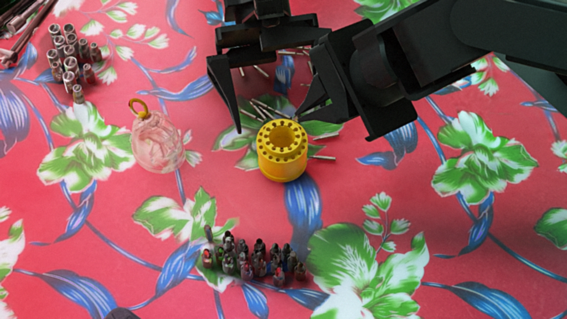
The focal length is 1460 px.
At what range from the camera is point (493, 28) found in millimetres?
1175

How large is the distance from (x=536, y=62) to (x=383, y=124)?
172mm

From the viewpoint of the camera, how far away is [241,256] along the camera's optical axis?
4.551ft

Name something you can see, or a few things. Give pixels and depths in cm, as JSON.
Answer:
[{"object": "metal rod", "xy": [17, 24], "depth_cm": 154.4}, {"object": "translucent dome", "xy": [150, 143], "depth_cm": 142.4}, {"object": "metal socket", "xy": [90, 77], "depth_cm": 150.8}, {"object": "yellow tiered screwdriver bit holder", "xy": [287, 165], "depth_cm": 142.4}]

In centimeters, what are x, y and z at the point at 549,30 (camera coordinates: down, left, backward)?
(-10.1, -21.0, -115.2)

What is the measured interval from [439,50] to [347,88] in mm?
105

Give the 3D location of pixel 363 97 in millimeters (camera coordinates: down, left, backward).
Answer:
(-54, -70, -1283)

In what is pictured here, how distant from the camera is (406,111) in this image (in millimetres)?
1315

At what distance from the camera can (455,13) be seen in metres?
1.189

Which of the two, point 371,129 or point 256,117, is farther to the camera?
point 256,117

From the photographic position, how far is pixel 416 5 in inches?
48.28

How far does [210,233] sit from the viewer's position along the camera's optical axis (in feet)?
4.634

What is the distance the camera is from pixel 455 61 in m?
1.208

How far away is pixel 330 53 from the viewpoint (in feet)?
4.207

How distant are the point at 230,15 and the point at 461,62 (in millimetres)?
342

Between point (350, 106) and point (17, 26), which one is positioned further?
point (17, 26)

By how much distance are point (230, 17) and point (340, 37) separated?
221 millimetres

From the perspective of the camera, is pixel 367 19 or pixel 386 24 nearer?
pixel 386 24
